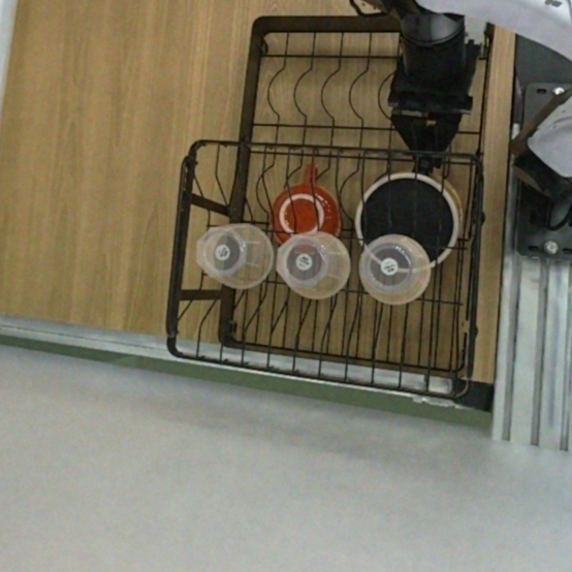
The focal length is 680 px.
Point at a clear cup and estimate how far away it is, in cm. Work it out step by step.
Position in the image: (398, 259)
Endpoints: (394, 234), (394, 304)
Size in the image = 304 - 234 = 70 px
True size ≈ 6.2 cm
Depth = focal length × true size / size in the image = 680 × 6.2 / 70 = 60.2 cm
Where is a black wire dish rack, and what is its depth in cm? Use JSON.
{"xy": [334, 25], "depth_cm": 83.9}
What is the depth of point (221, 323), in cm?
80.9
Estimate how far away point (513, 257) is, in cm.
79.8
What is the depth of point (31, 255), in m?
0.961
